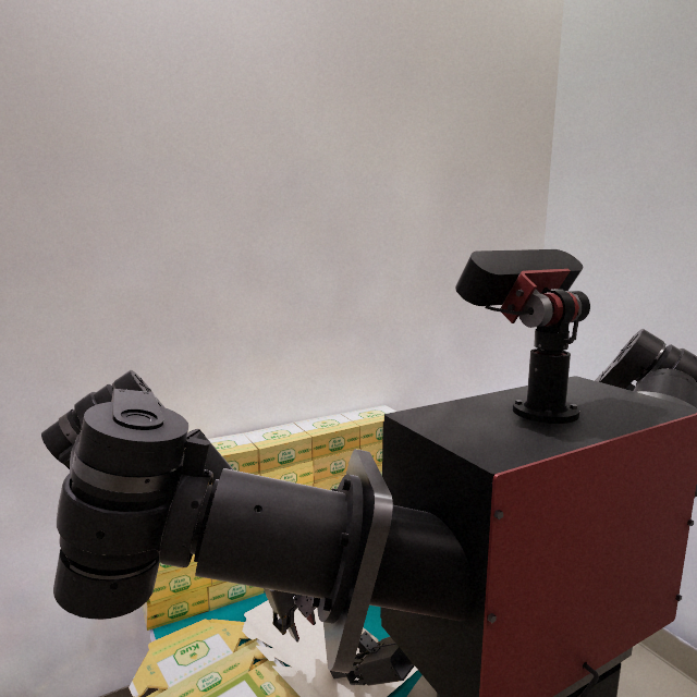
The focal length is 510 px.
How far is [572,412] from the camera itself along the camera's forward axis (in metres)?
0.538

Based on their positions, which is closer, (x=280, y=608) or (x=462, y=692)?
(x=462, y=692)

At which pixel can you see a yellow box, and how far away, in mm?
(276, 442), 1300 mm

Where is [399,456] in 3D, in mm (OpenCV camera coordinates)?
(53, 113, 535)

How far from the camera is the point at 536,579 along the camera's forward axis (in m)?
0.465

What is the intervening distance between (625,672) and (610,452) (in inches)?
57.21

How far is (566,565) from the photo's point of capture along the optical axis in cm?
48.4

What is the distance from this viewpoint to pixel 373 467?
480 mm

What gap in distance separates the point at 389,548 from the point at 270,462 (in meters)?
0.879

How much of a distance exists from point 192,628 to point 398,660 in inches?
21.30

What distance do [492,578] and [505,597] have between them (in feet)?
0.099

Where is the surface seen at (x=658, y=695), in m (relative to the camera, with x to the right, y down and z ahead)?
(0.866, 0.970, 1.436)

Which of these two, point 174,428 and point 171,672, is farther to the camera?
point 171,672

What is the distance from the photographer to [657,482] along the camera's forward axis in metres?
0.536

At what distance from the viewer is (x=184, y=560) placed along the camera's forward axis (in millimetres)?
427

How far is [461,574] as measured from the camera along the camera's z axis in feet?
1.473

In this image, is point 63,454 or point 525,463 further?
point 63,454

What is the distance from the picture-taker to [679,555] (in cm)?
59.1
